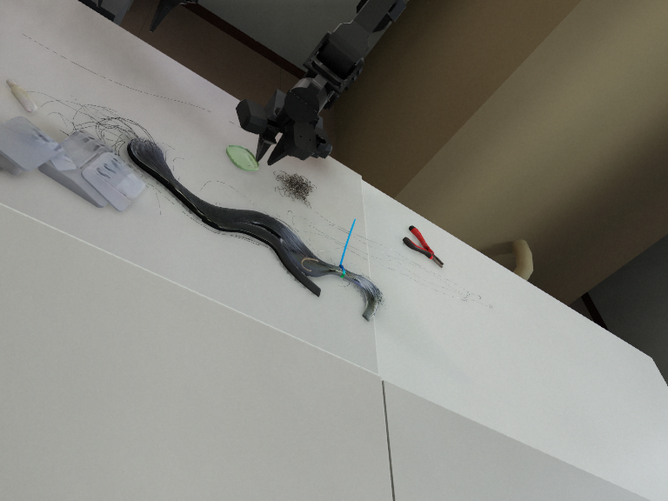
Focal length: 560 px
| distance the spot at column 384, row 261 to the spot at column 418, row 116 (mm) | 1461 |
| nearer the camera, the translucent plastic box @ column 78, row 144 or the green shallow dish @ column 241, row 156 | translucent plastic box |
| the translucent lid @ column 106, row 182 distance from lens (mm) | 796 |
